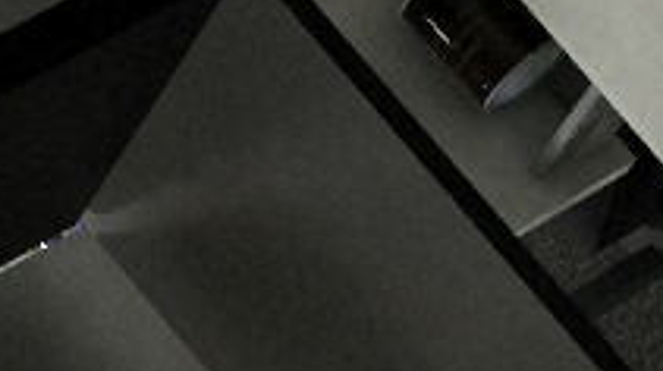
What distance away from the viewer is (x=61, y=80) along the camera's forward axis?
318.5cm

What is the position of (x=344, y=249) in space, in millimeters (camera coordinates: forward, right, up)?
(3298, 7, -37)

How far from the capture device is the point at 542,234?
5.588 meters

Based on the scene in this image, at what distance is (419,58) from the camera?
4.413 metres

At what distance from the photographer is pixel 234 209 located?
335.1 cm

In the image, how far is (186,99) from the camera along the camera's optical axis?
10.959 feet

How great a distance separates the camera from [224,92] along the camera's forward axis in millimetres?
3315

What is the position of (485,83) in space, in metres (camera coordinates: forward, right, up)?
(4.359, 0.115, 0.077)

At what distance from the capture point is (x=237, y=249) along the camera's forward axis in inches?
132.42

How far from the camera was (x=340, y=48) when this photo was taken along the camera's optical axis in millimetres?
3246

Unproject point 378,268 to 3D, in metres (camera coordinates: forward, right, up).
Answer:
(3.283, 0.027, -0.047)

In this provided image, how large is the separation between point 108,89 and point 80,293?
0.807 feet

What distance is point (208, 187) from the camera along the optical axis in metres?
3.358
